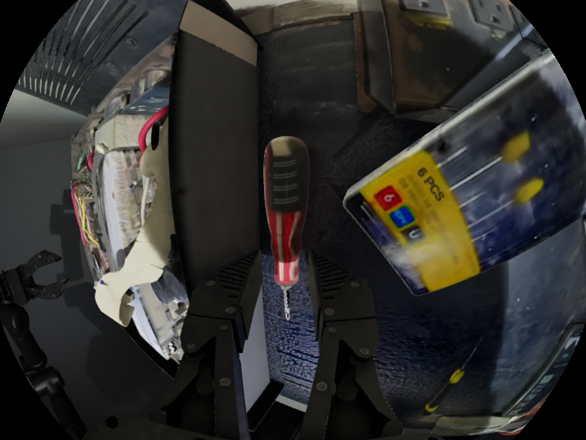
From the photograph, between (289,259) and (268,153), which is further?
(289,259)

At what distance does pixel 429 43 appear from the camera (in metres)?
0.069

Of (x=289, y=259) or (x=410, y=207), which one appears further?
(x=289, y=259)

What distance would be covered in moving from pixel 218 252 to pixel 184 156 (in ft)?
0.228

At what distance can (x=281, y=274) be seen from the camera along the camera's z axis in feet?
0.538

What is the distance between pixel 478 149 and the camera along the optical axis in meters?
0.068

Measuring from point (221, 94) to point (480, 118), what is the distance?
0.490 ft

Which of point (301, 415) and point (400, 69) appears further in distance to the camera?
point (301, 415)

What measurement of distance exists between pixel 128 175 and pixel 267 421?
0.745 meters

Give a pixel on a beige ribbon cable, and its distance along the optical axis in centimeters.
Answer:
[149,264], 12.6 centimeters

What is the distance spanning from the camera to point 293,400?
25.3 centimetres

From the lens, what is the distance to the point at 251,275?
12.2cm

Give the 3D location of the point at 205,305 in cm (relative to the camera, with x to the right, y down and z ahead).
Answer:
(-4.2, 4.1, 9.0)

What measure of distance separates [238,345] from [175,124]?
118 mm

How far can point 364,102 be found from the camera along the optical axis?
126 millimetres

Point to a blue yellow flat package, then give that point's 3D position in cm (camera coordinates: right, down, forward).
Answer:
(453, 187), at (7.9, -1.6, 8.3)

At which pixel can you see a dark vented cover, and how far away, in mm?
(149, 36), 116 mm

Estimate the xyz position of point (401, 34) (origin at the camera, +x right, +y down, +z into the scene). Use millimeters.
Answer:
(59, -101, 74)

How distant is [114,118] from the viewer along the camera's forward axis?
0.129 m

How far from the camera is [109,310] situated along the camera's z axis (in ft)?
0.446
